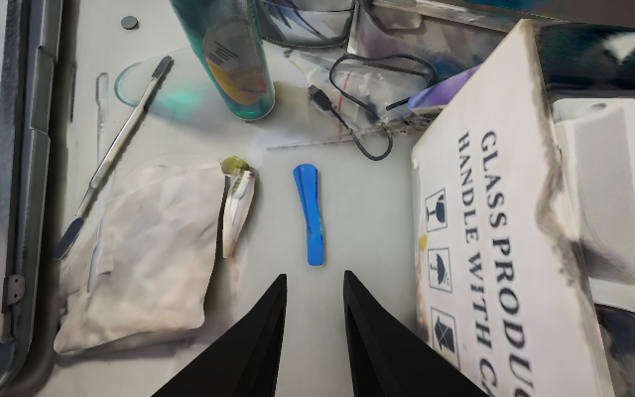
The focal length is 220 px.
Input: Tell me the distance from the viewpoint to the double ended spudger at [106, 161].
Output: About 0.161 m from the camera.
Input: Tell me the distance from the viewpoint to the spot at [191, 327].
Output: About 0.122 m from the camera.
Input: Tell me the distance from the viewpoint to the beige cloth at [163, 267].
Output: About 0.136 m from the camera.
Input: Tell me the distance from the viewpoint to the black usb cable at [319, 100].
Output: About 0.175 m from the camera.
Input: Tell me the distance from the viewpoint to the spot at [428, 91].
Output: About 0.148 m from the camera.
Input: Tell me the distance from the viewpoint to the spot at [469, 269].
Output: About 0.095 m from the camera.
